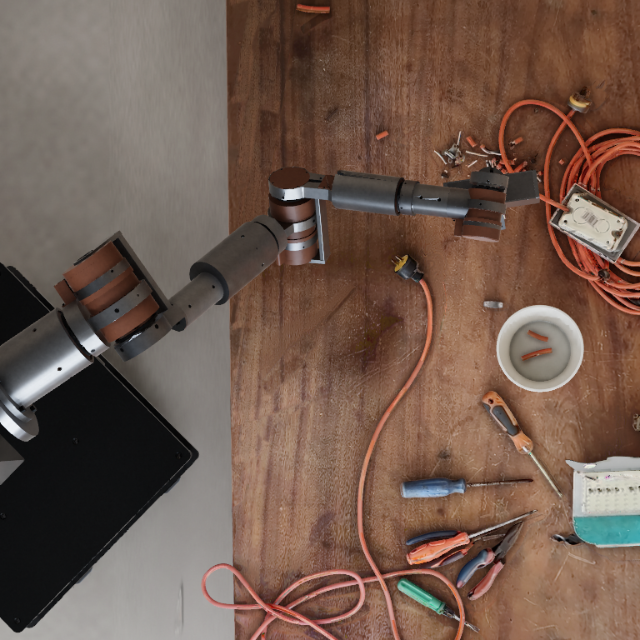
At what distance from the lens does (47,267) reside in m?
4.24

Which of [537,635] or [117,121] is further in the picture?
[117,121]

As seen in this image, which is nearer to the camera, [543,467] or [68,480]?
[543,467]

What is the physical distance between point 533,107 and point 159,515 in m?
1.30

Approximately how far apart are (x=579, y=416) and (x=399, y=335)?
1.048 ft

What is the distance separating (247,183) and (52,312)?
603mm

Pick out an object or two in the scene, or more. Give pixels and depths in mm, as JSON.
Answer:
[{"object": "cream margarine tub", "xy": [563, 330], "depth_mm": 3328}, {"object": "blue handled screwdriver", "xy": [414, 487], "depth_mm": 3319}]

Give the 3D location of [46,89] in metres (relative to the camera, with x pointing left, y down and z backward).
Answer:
(0.565, -0.476, -4.260)

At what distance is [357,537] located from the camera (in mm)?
3357

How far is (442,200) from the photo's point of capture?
3.03 meters

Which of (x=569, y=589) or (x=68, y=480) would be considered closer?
(x=569, y=589)

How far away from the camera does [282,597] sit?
131.96 inches

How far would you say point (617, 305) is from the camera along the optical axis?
10.907 ft

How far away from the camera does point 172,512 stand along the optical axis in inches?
164.91

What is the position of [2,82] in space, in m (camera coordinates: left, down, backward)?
(0.657, -0.491, -4.271)

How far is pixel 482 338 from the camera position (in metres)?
3.35

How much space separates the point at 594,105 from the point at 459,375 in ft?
1.61

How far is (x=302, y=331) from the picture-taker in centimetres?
338.4
